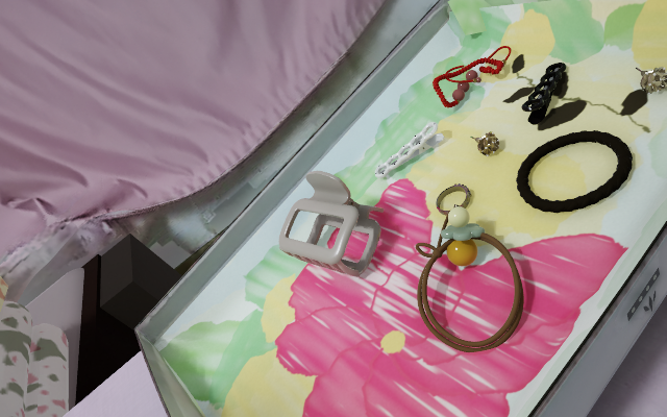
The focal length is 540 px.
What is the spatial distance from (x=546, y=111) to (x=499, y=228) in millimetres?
91

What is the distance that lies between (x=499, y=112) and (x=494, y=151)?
0.040m

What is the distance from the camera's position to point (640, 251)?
22.1cm

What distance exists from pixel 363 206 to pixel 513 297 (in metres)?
0.117

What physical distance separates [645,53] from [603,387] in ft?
0.691

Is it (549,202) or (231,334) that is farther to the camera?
(231,334)

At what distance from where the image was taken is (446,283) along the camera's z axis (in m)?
0.292

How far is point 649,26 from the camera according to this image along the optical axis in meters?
0.322

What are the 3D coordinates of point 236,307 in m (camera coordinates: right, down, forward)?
(-0.068, 0.069, 0.380)

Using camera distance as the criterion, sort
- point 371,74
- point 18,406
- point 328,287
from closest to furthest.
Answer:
point 328,287 < point 371,74 < point 18,406

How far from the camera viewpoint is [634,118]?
11.65 inches

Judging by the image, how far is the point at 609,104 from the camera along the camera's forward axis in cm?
31.3

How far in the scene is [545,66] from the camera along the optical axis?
0.368 metres

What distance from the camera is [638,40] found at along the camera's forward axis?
1.076 ft

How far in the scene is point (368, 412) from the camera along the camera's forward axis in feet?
0.873

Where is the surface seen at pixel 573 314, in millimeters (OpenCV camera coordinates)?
(106, 47, 239)

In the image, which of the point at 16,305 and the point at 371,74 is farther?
the point at 16,305

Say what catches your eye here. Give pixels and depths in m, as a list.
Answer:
- brown hair tie [460,253]: 0.283 m
- red cord bracelet [464,83]: 0.392 m
- small jewellery ornament [491,145]: 0.333 m
- black hair clip [553,77]: 0.351 m
- white hair clip [428,143]: 0.381 m
- black hair tie [621,174]: 0.270 m
